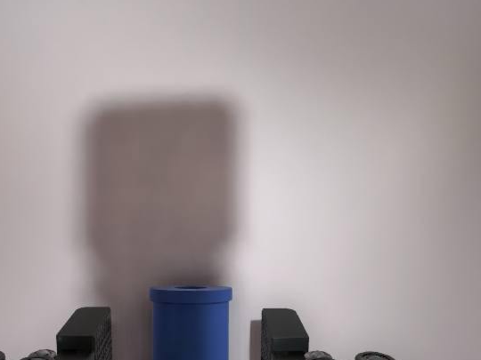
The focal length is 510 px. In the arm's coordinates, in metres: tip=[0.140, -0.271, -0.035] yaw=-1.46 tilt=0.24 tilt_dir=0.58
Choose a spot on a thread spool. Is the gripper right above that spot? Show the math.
Thread spool: at (180, 312)
Where the gripper would land: (189, 343)
Gap right in the picture ≈ -0.002 m
Gap up in the picture ≈ 0.007 m
Picture right, in the arm's axes = (cos(yaw), sin(yaw)) = (cos(-1.46), sin(-1.46)) = (0.111, -0.994)
Picture up, in the arm's axes = (-sin(yaw), cos(yaw)) = (0.994, 0.111)
Move = gap right × picture right + gap up × picture up = -0.002 × (0.111, -0.994) + 0.007 × (0.994, 0.111) = (0.007, 0.003) m
Target = tip + move = (0.140, -0.271) + (0.007, 0.003) = (0.147, -0.268) m
Distance to move = √(0.007² + 0.003²) = 0.008 m
Lined up (within 0.02 m)? 0.008 < 0.02, so yes
